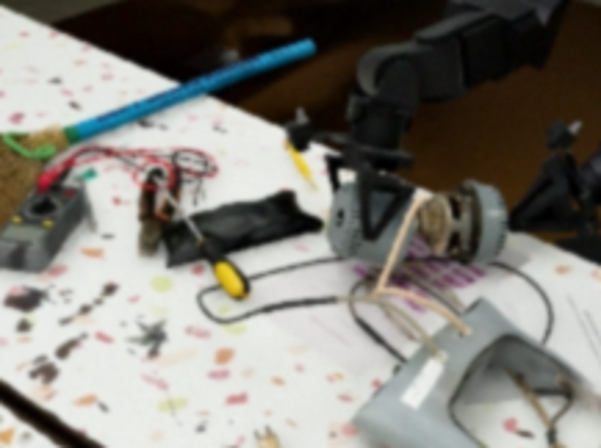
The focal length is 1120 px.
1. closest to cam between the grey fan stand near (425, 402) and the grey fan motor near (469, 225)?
grey fan stand
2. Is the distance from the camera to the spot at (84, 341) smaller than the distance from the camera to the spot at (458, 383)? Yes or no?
No
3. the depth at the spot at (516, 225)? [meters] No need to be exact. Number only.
1.3
